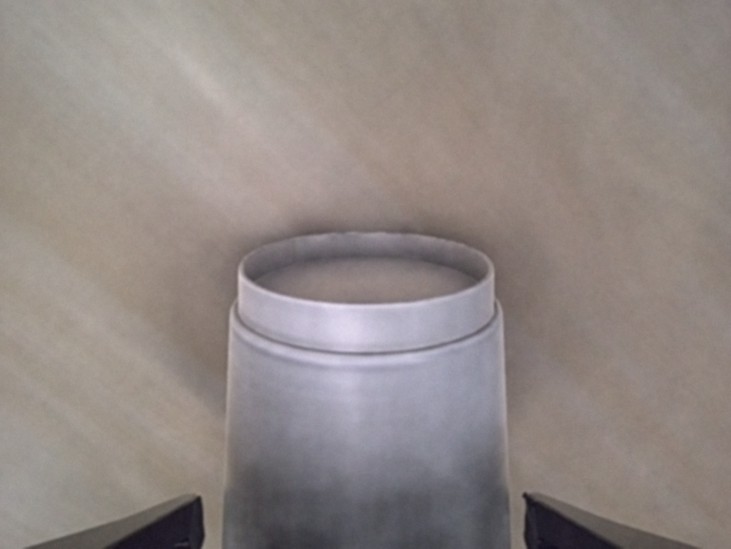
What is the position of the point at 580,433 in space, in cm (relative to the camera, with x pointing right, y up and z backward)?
(7.3, -5.4, -19.5)

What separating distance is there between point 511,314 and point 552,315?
0.50 inches

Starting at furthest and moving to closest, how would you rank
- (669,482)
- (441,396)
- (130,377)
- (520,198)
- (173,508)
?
(669,482) > (130,377) > (520,198) > (173,508) > (441,396)

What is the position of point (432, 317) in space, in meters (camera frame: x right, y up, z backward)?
(0.013, -0.008, -0.110)

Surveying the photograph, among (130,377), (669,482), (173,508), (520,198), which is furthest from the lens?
(669,482)

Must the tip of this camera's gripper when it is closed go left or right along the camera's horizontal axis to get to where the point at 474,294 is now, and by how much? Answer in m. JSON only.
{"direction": "right", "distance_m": 0.023}

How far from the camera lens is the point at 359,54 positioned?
142mm

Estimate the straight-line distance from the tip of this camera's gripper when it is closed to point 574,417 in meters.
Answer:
0.079

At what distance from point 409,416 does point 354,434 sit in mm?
11

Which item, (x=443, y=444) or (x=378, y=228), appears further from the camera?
(x=378, y=228)

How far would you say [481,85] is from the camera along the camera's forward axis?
0.478ft

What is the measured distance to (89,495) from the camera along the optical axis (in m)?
0.203

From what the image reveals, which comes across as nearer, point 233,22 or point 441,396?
point 441,396

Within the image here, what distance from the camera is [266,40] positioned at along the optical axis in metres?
0.140

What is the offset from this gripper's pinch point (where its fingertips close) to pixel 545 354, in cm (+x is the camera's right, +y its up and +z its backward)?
(5.8, 4.2, -1.9)

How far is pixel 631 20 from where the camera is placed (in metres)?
0.140

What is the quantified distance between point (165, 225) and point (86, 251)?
25 millimetres

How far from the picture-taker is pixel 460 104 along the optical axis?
0.148 m

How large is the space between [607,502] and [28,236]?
212 mm

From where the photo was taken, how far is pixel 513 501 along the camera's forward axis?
0.682ft

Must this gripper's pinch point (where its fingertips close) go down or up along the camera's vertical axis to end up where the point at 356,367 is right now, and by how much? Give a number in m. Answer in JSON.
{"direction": "up", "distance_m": 0.050}

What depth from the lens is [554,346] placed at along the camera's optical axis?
0.590 feet

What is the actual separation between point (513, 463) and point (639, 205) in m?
0.098

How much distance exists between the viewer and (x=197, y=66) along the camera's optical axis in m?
0.143

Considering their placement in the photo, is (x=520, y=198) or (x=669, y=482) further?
(x=669, y=482)

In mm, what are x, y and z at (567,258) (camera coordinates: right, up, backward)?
(59, 5, -167)

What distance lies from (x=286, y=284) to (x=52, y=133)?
0.074 meters
